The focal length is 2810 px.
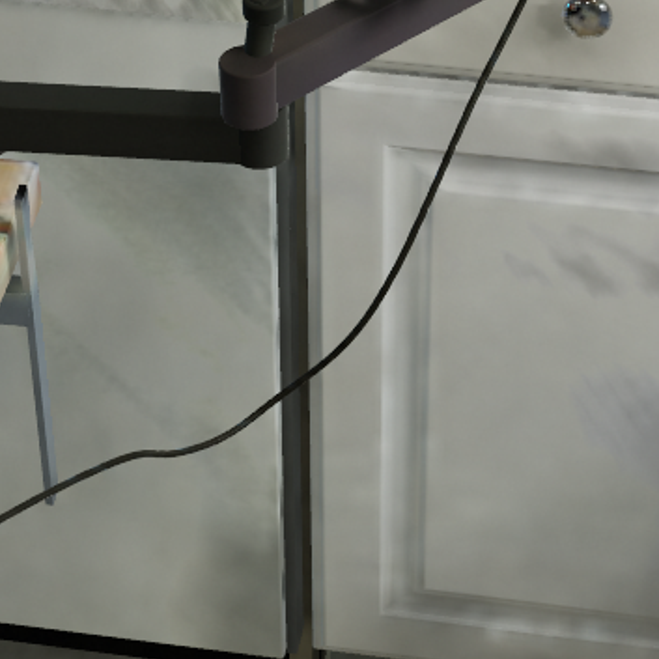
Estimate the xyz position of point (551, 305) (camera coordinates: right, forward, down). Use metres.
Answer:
(0.163, 2.063, -0.018)

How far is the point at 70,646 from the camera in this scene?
2.507m

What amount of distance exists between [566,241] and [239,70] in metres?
0.878

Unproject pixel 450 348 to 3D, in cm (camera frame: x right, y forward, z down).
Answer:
(9.1, 210.7, 1.4)

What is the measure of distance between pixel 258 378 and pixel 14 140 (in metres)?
0.951

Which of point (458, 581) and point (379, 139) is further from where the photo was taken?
point (458, 581)

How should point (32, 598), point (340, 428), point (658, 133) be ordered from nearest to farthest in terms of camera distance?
point (658, 133)
point (340, 428)
point (32, 598)

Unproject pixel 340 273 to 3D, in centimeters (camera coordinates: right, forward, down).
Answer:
(0.8, 207.8, -4.1)

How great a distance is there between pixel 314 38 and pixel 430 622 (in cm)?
117.4

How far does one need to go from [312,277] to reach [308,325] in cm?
5.0

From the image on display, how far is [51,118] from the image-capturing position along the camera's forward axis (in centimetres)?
120.4

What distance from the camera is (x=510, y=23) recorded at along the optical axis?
1.530 metres

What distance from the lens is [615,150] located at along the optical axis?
6.438ft

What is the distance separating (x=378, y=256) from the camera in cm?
206.2

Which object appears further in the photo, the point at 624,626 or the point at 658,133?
the point at 624,626

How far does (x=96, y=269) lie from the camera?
6.925ft

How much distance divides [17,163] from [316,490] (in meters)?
0.624

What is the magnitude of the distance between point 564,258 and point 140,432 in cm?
39.0

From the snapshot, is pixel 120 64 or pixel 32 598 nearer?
pixel 120 64

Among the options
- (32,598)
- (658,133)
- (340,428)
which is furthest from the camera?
(32,598)

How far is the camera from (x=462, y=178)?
2007mm

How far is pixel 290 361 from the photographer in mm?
2154

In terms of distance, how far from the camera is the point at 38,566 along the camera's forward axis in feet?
7.673
